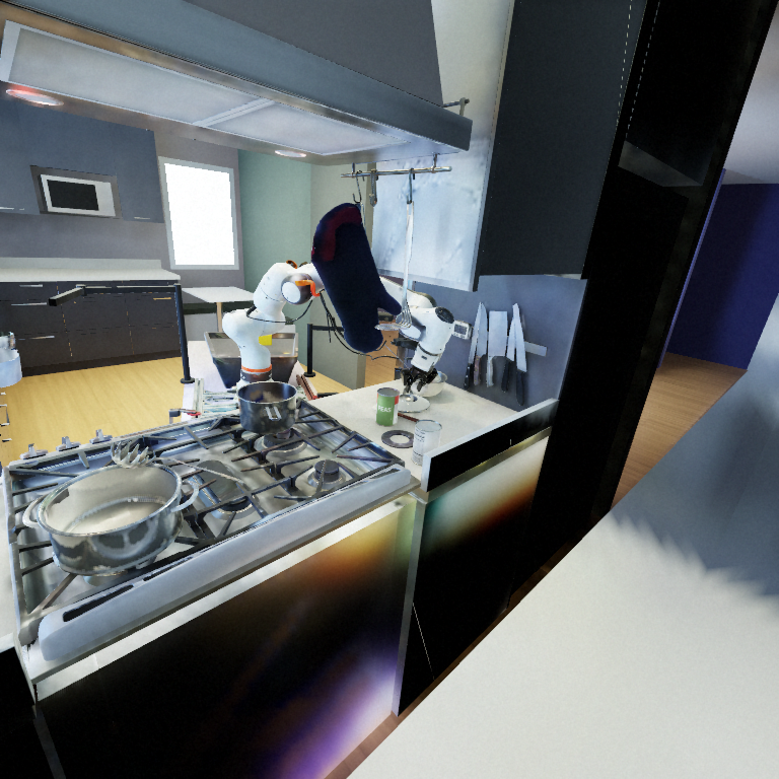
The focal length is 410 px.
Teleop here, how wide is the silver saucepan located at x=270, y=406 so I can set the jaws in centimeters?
15 cm
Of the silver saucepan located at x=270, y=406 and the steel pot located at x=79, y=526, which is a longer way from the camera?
the silver saucepan
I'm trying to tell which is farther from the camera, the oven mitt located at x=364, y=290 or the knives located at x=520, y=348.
the knives
